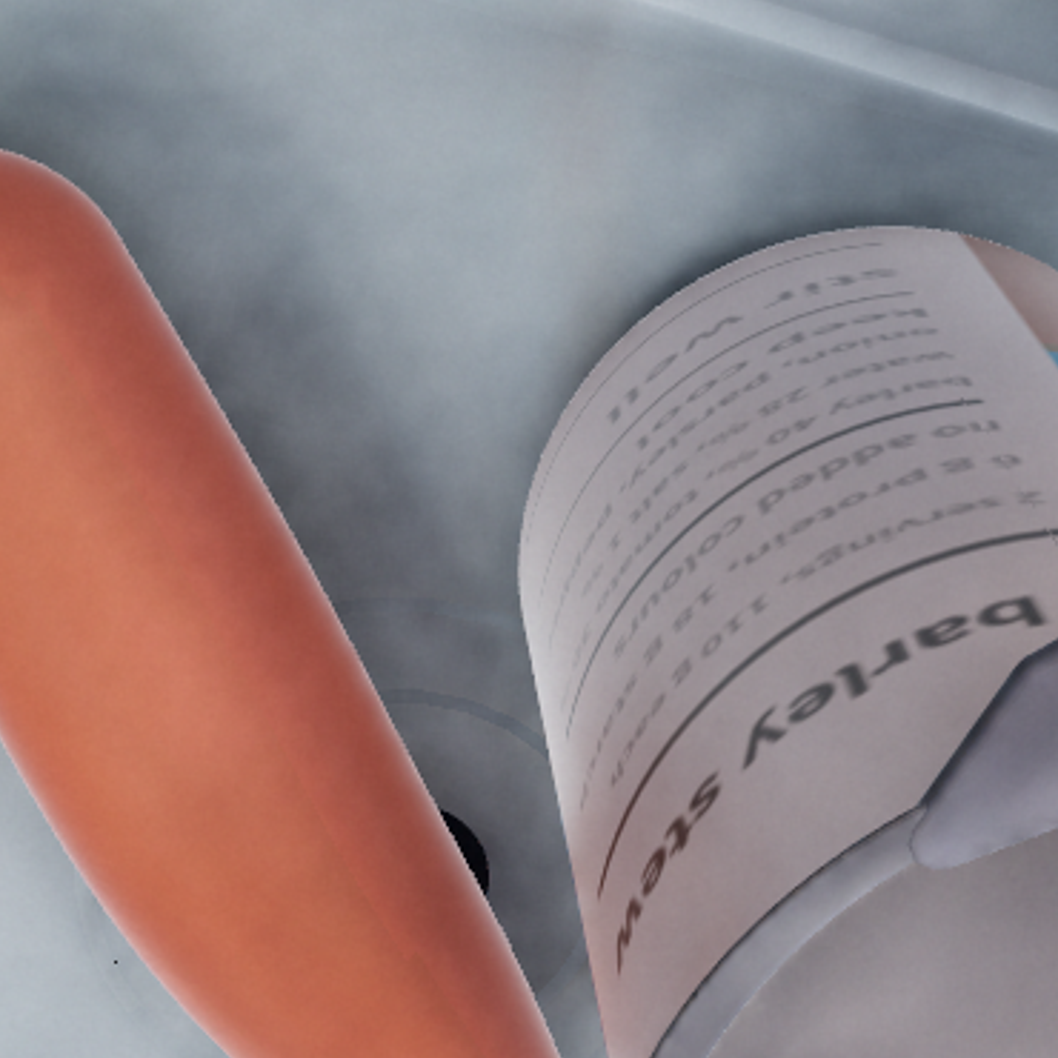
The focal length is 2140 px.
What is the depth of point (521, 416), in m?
0.185
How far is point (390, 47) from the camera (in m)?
0.165
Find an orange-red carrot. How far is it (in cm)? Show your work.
Location: (155, 556)
Edges: (31, 793), (339, 622)
Apparent size = sqrt((339 - 31)^2 + (793 - 622)^2) = 352 px
Physical size: about 2.8 cm
Depth = focal length * physical size / apparent size = 2140 * 2.8 / 352 = 17.0 cm
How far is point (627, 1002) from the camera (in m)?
0.130
